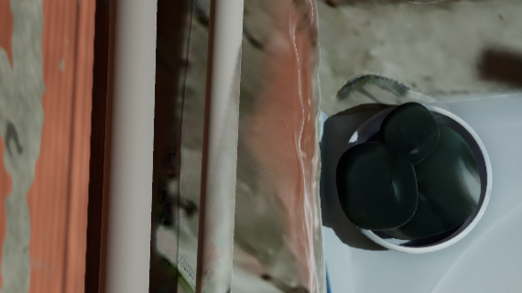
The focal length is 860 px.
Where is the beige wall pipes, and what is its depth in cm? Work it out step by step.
Position in the image: (134, 47)
Endpoints: (101, 218), (151, 220)
Apparent size = √((151 - 101)² + (220 - 218)²) = 50 px
Real size ≈ 2.3 cm
Distance = focal length × real size / apparent size = 860 × 2.3 / 50 = 39.6 cm
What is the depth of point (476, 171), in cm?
65.4
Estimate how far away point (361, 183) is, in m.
0.63
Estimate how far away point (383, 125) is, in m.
0.64
